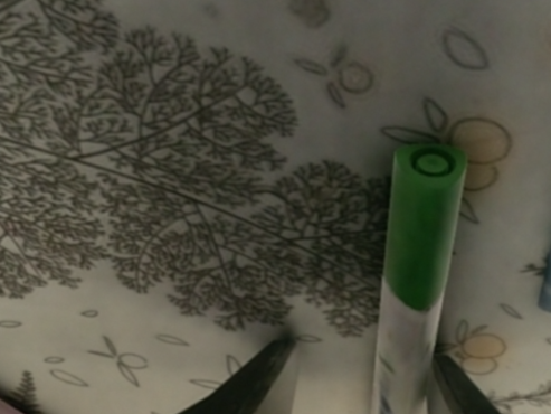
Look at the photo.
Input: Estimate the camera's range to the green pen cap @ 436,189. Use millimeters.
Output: It's 91 millimeters away.
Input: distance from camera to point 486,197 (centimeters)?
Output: That's 10.6 centimeters.
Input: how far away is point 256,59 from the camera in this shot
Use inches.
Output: The depth is 3.7 inches.
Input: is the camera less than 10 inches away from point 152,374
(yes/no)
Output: yes
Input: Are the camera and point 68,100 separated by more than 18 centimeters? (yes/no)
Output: no
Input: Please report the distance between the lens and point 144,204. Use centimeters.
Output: Approximately 12.1 centimeters.
